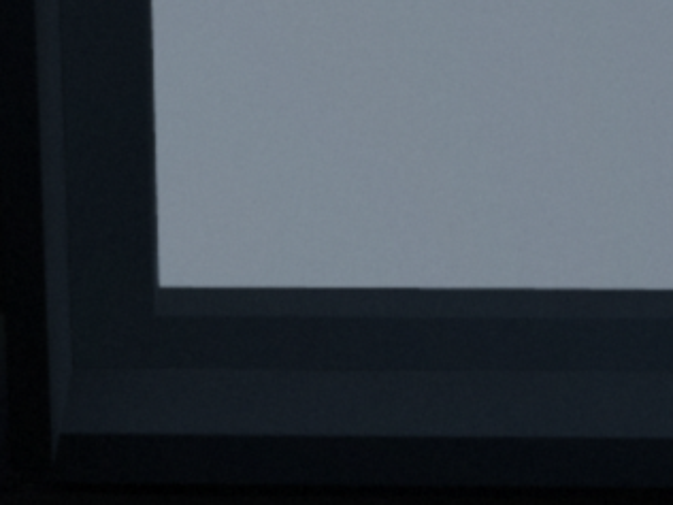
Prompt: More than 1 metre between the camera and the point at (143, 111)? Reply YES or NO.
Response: YES.

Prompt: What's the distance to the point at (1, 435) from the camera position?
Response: 2.06 metres.

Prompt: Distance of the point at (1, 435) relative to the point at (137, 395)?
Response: 0.14 metres.

